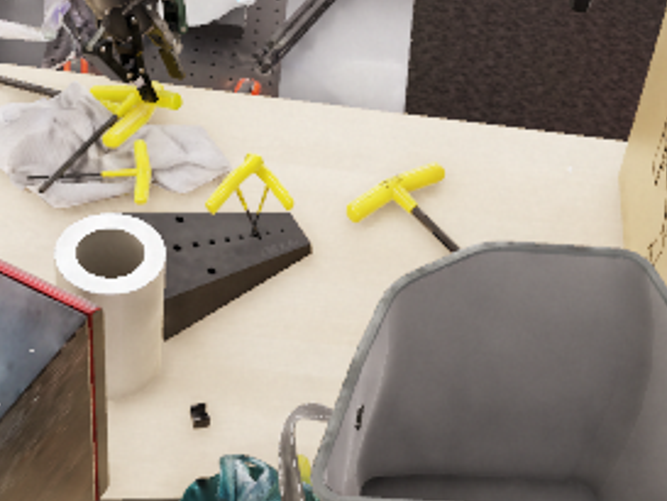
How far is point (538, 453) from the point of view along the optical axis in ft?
4.920

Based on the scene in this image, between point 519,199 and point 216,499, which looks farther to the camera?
point 519,199

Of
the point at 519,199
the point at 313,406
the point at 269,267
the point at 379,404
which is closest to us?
the point at 313,406

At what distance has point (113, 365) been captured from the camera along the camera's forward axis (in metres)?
1.511

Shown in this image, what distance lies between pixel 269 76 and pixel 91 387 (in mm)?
825

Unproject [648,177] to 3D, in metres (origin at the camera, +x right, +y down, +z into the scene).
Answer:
(0.334, -0.078, 1.679)

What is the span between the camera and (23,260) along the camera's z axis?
1.660m

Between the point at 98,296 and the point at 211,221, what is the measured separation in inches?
10.54

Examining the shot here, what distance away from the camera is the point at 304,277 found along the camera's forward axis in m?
1.684

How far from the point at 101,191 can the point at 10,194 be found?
9.6 cm

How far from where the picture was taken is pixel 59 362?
122.9 cm

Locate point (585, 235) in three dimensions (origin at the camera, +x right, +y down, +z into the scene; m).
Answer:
(0.281, -0.016, 1.771)

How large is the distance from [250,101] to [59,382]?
27.01 inches

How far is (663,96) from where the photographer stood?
164.5 centimetres

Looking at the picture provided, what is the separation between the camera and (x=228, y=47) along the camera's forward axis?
6.856 ft

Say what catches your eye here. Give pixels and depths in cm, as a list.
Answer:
- dark grey container (519,404): 144.4 cm
- grey cloth (40,133): 172.8 cm

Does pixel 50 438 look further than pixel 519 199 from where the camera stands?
No

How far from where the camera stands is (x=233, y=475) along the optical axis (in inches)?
56.52
